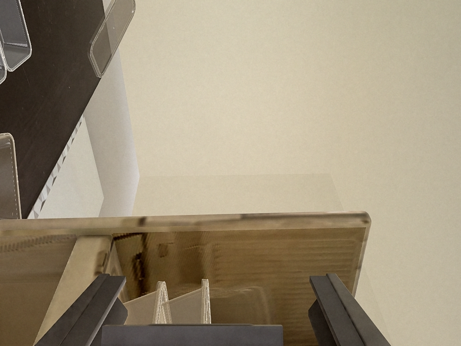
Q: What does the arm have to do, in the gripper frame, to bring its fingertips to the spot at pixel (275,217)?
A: right by 0.048 metres, down by 0.023 metres, forward by 0.187 metres
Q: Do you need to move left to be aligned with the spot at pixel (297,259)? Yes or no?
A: no
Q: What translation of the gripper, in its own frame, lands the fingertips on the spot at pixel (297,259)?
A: right by 0.072 metres, down by 0.070 metres, forward by 0.200 metres
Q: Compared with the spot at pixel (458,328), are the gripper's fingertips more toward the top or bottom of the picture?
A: top
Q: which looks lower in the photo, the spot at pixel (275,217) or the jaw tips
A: the jaw tips
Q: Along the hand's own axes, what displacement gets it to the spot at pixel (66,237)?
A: left by 0.150 metres, down by 0.043 metres, forward by 0.187 metres
